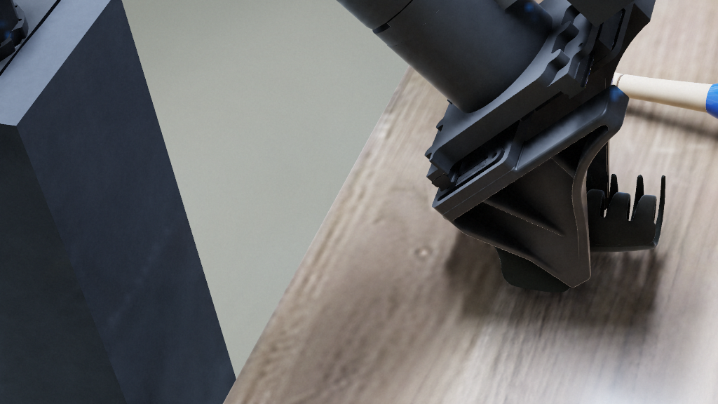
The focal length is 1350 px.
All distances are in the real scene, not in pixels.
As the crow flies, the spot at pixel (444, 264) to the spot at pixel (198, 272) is forty-three centimetres.
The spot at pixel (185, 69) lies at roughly two hundred twenty-five centimetres from the camera.
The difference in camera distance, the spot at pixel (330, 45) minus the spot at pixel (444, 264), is one hundred fifty-seven centimetres.
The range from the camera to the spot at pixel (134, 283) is ninety-seven centimetres.
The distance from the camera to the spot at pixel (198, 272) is one hundred seven centimetres.
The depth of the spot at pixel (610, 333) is sixty-three centimetres.
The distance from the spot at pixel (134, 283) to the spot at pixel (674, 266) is forty-five centimetres.
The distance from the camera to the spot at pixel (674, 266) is sixty-five centimetres.
